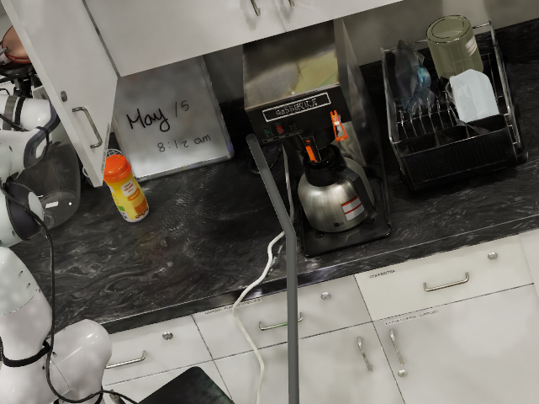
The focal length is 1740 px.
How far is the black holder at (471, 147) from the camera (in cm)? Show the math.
True size: about 25.5 cm
Edge pixels: (402, 167), (511, 138)
Apparent size = sqrt((511 - 402)^2 + (167 - 138)^2) = 113 px
Distance from the camera = focal length * true size / apparent size = 1740 * 25.5 / 113 = 392.7 cm
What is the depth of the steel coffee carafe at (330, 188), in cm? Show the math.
True size: about 16.2 cm
Edge pixels: (300, 200), (365, 176)
Apparent size = sqrt((365 - 300)^2 + (200 - 176)^2) = 69 px
Distance from the camera = focal length * true size / apparent size = 1740 * 16.2 / 69 = 408.5 cm
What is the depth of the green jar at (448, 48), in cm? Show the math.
True size: about 11.0 cm
Edge pixels: (431, 53), (475, 41)
Apparent size = sqrt((475 - 431)^2 + (53 - 41)^2) = 46 px
Distance from the camera = focal length * true size / apparent size = 1740 * 11.0 / 46 = 416.1 cm
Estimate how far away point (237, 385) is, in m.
4.255
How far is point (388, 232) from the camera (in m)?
4.009
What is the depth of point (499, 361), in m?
4.235
